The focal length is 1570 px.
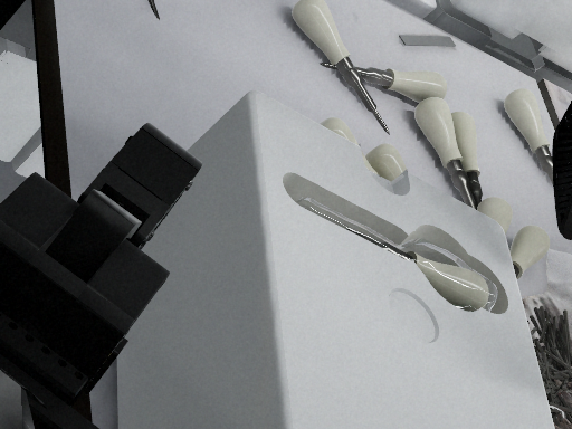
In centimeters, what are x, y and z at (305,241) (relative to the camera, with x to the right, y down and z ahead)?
(0.8, 1.2, 67.0)

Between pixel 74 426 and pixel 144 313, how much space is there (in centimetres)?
25.9

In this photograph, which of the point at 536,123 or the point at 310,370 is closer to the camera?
the point at 310,370

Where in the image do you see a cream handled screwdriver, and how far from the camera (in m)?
[441,132], 1.028 m

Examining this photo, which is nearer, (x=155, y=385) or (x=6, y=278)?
(x=6, y=278)

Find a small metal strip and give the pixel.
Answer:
(427, 40)

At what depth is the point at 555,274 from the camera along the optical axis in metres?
1.042

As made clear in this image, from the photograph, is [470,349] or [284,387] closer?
[284,387]

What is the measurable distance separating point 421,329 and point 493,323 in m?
0.055

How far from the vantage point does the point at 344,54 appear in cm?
100.9

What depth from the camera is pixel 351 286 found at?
0.672 meters

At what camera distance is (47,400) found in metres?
0.449

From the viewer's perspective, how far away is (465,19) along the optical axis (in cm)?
119.3

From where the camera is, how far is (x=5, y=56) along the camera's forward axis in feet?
3.814

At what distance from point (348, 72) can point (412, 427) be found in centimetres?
41.2

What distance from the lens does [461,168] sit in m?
1.024

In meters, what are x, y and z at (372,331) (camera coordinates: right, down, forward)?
(0.036, 0.049, 0.662)

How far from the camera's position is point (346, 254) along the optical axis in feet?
2.249

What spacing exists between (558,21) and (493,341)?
20.93 inches
